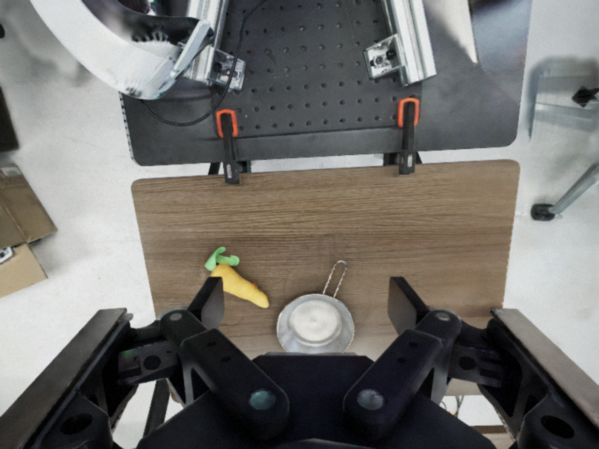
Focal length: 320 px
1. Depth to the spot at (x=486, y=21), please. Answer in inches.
It's roughly 17.8 in from the lens.
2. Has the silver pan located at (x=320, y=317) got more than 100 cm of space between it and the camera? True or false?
false
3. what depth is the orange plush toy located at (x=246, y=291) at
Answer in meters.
It's about 0.544 m away.
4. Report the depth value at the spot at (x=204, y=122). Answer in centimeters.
49.6 cm from the camera.
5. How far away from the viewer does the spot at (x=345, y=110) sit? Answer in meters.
0.475 m from the camera.
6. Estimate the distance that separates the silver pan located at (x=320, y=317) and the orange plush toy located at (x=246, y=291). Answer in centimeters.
It's about 14.6 cm.
